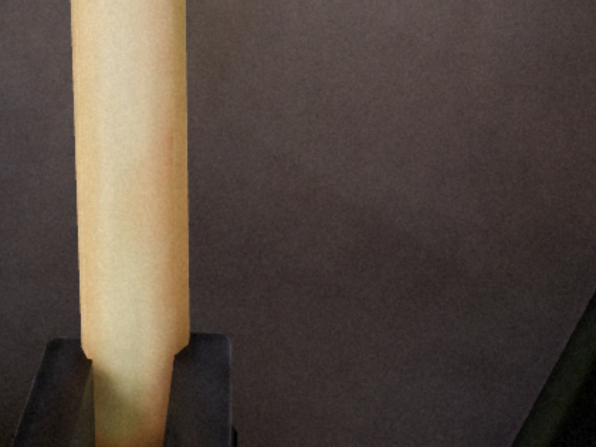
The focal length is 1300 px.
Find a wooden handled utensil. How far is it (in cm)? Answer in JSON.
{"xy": [114, 151], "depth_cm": 14.8}
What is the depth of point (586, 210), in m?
0.393
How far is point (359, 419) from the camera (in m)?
0.409
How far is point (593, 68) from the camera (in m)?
0.384
